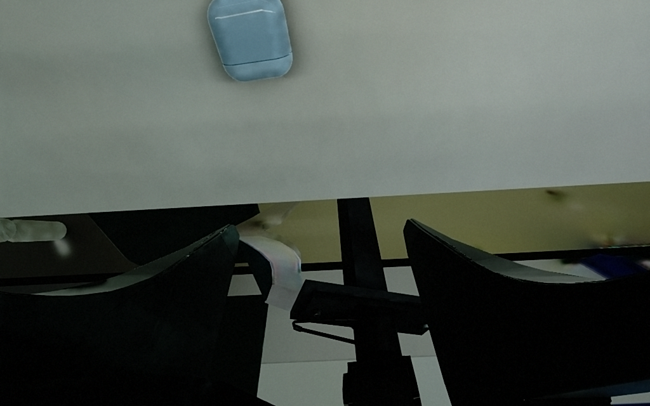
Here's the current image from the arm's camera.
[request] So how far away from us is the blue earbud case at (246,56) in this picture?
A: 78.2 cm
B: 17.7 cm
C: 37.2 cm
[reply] B: 17.7 cm
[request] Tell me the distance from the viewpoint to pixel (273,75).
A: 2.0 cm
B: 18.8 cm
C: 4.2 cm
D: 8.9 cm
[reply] B: 18.8 cm
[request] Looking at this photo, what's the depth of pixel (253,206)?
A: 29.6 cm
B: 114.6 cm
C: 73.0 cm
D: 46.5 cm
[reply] C: 73.0 cm
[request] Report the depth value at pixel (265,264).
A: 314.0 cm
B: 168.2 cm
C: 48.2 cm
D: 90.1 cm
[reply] C: 48.2 cm
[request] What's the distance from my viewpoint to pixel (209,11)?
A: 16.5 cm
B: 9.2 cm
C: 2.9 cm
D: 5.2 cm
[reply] A: 16.5 cm
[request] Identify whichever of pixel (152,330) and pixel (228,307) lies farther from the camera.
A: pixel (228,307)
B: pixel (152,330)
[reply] A: pixel (228,307)
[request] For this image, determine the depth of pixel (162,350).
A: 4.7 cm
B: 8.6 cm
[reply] B: 8.6 cm
